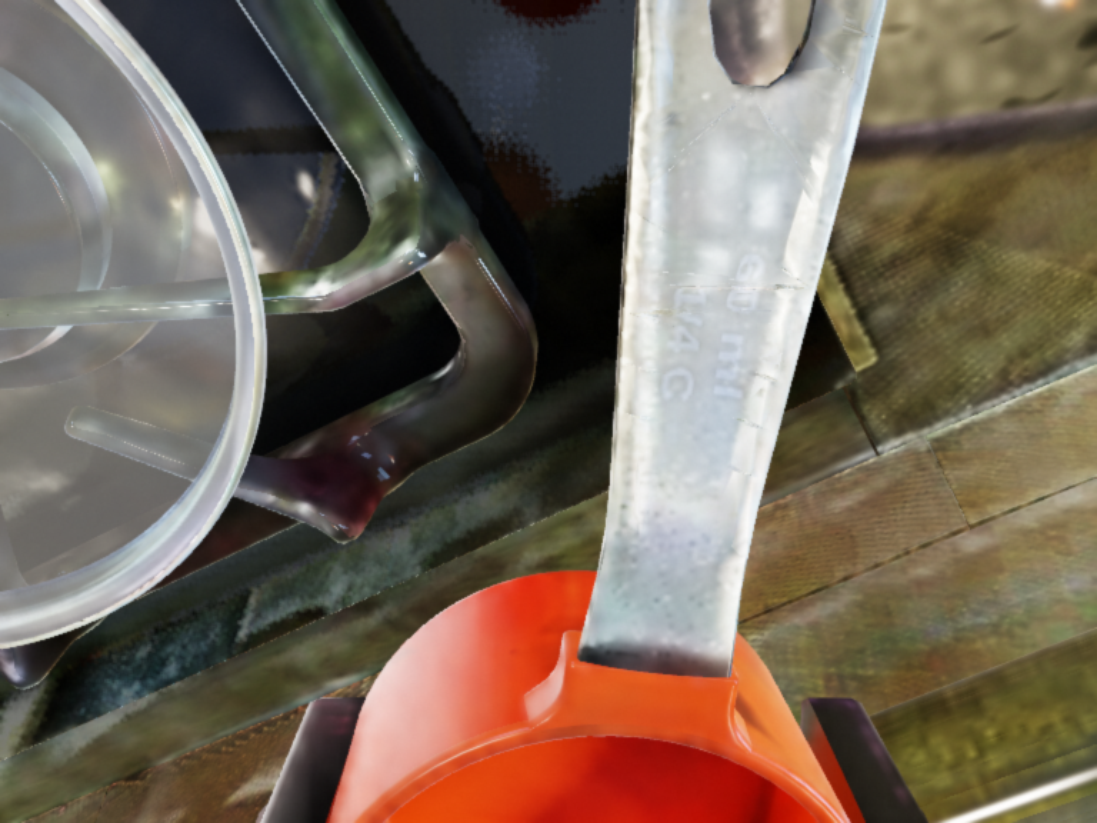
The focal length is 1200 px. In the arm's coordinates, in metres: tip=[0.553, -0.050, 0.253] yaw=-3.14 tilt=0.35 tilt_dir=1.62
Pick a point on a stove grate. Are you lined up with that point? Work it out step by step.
Stove grate: at (460, 397)
Where the gripper would land: (552, 159)
Offset right in the image ≈ -0.024 m
Offset up in the image ≈ -0.053 m
Image right, in the arm's axes = (cos(yaw), sin(yaw)) = (cos(-3.14), sin(-3.14)) = (-1.000, -0.002)
Image up, in the arm's axes = (-sin(yaw), cos(yaw)) = (0.002, -1.000)
Move = offset right * image right + offset up * image up = -0.024 * (-1.000, -0.002) + (-0.053) * (0.002, -1.000) = (0.024, 0.053) m
New position = tip + move = (0.553, -0.050) + (0.024, 0.053) = (0.577, 0.003) m
Length of the move = sqrt(0.024^2 + 0.053^2) = 0.058 m
Lined up (within 0.02 m)? 0.058 >= 0.02, so no
